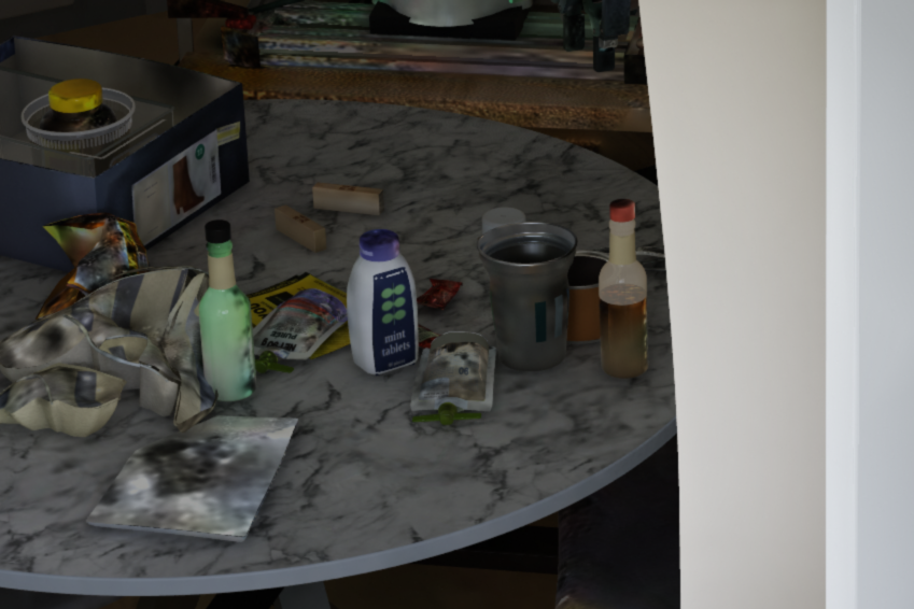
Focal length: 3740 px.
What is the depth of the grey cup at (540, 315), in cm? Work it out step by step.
Actual size ≈ 14.4 cm
Edges: (522, 221), (551, 367)
Size in pixels = √((551 - 522)² + (367 - 221)²) = 149 px
Depth = focal length × actual size / size in pixels = 3740 × 14.4 / 149 = 361.4 cm
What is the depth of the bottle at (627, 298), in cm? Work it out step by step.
Actual size ≈ 4.6 cm
Edges: (598, 299), (646, 298)
Size in pixels = √((646 - 598)² + (299 - 298)²) = 48 px
Depth = focal length × actual size / size in pixels = 3740 × 4.6 / 48 = 358.4 cm
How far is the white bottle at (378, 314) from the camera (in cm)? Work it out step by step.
Actual size ≈ 6.7 cm
Edges: (347, 316), (417, 312)
Size in pixels = √((417 - 347)² + (316 - 312)²) = 70 px
Depth = focal length × actual size / size in pixels = 3740 × 6.7 / 70 = 358.0 cm
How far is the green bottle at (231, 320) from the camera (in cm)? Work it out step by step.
Actual size ≈ 5.0 cm
Edges: (199, 323), (251, 319)
Size in pixels = √((251 - 199)² + (323 - 319)²) = 52 px
Depth = focal length × actual size / size in pixels = 3740 × 5.0 / 52 = 359.6 cm
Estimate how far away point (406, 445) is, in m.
3.481
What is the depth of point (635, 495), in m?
3.949
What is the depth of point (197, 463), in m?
3.437
